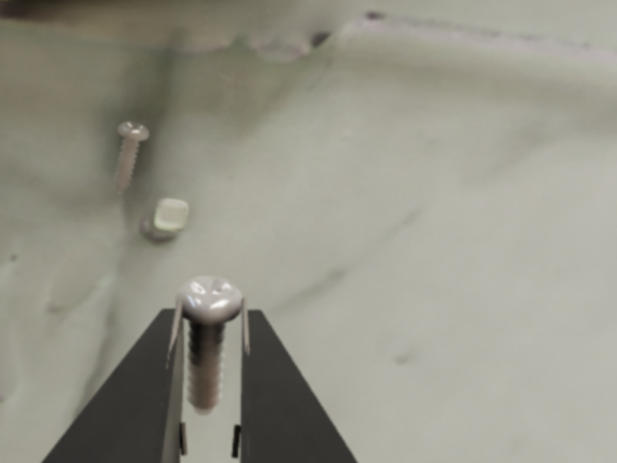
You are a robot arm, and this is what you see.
How far from the camera would you say the spot at <215, 374> is? Tell me briefly. -> 2.7 inches from the camera.
How far from the camera would you say the small silver screw at pixel <218, 299> is? Tell me briefly. -> 2.6 inches from the camera.
How far from the camera would you say the spot at <191, 381> is? Tell me briefly. -> 2.8 inches from the camera.
How far from the camera would you say the spot at <157, 437> is? Tell me briefly. -> 1.7 inches from the camera.
How far from the camera would you say the spot at <200, 377> is? Tell me briefly. -> 2.7 inches from the camera.
